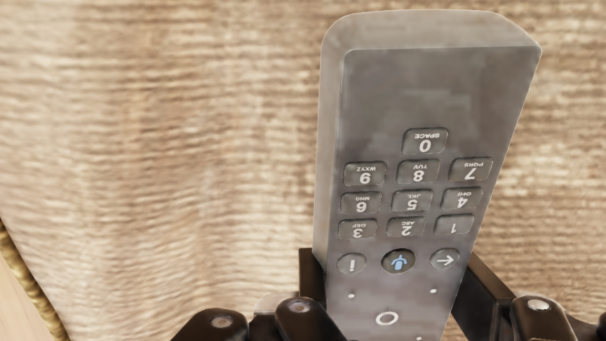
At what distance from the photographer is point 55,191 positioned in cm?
16.3

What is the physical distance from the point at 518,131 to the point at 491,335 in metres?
0.079

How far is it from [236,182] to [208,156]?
0.058ft

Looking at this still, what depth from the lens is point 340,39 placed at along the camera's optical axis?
10.5cm

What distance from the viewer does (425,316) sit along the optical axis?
0.162m

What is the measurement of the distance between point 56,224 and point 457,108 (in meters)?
0.139

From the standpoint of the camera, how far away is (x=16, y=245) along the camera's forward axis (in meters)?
0.182

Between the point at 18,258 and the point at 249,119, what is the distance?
0.104 metres

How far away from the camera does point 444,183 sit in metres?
0.126

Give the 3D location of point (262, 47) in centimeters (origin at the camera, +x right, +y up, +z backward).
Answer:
(-1.3, 3.9, -15.6)

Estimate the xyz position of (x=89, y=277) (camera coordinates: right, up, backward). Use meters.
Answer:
(-0.082, -0.041, -0.187)

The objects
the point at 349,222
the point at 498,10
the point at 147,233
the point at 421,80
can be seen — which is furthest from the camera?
the point at 147,233

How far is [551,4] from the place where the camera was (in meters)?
0.150

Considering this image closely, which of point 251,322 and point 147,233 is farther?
point 147,233

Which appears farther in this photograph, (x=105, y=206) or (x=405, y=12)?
(x=105, y=206)

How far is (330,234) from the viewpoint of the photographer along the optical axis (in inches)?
5.25

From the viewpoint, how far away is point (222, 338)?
106 millimetres
